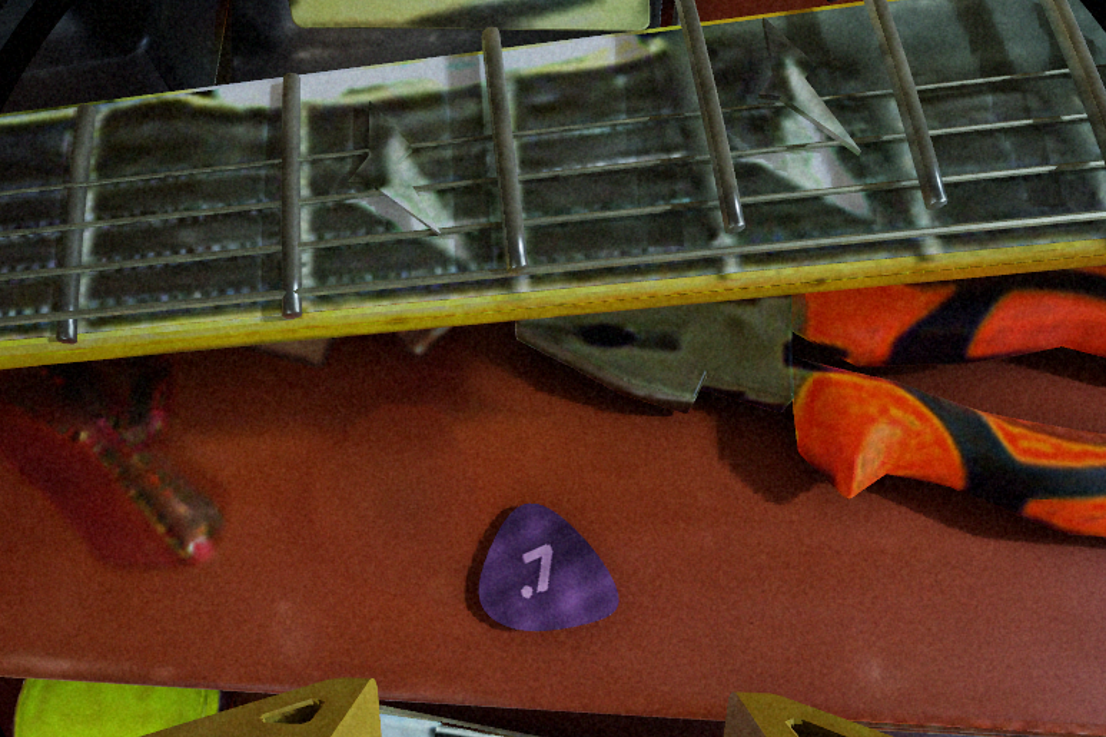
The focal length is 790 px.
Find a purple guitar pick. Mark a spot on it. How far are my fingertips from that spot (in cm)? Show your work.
Where the fingertips would meet: pixel (545, 716), depth: about 9.9 cm
Purple guitar pick: pixel (540, 570), depth: about 15.2 cm
Forward = object depth - fingertip depth = 15.2 - 9.9 = 5.3 cm
Right of the fingertips: about 0.2 cm
Down from the fingertips: about -0.7 cm
Distance = sqrt(forward^2 + right^2 + down^2) = sqrt(5.3^2 + 0.2^2 + (-0.7)^2) = 5.3 cm
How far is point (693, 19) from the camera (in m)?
0.117
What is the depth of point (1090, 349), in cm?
15.4
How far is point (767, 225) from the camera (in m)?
0.112
